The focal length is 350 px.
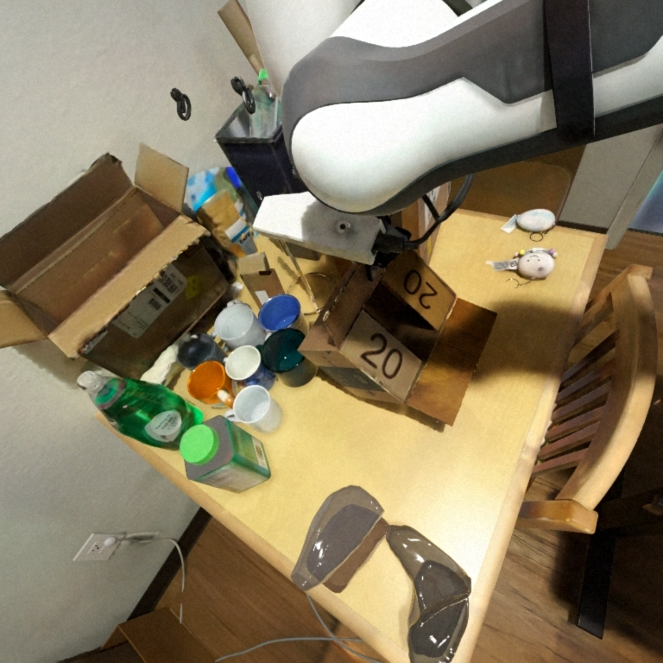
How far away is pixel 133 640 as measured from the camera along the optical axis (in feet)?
3.567

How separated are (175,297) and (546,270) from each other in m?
0.768

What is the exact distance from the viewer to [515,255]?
0.784 m

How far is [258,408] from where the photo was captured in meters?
0.764

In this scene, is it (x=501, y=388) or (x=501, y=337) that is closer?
(x=501, y=388)

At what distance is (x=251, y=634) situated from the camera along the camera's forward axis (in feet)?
3.969

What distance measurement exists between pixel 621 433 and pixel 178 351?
0.809 m

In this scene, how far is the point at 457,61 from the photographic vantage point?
0.144 metres

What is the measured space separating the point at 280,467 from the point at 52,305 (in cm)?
55.1

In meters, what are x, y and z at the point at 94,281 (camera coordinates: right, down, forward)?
(-0.495, -0.104, 0.739)

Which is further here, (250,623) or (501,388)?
(250,623)

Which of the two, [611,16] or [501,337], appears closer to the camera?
[611,16]

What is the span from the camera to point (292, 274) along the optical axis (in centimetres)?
95.5

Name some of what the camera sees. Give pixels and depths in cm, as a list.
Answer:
- translucent grey plastic packaging (339, 539): 48.7 cm
- wooden chair (637, 326): 56.9 cm
- brown bag (221, 227): 88.3 cm
- open box (116, 294): 57.3 cm
- green dish soap bottle (167, 414): 68.1 cm
- white mug (261, 413): 75.8 cm

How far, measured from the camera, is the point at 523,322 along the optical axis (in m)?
0.725

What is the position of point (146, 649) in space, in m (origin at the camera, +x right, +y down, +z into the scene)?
(-0.567, 0.974, 1.082)

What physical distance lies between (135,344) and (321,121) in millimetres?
665

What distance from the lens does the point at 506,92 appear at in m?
0.144
